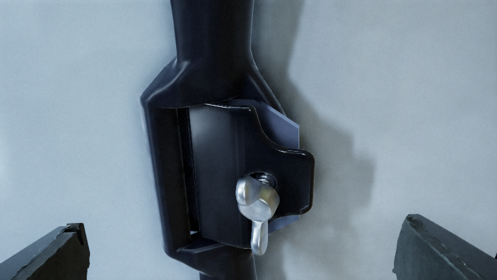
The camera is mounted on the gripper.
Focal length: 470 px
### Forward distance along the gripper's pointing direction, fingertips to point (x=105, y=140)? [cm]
Something like 3.5 centimeters.

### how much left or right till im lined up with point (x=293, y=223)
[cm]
Probably 1.6 centimeters right.

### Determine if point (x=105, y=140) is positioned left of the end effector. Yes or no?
yes

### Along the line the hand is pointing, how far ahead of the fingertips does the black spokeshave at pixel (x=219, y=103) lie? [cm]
2.5 centimeters.

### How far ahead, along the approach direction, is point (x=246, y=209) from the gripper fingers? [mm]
17 millimeters from the fingertips.

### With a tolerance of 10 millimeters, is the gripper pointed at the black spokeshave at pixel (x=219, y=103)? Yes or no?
no

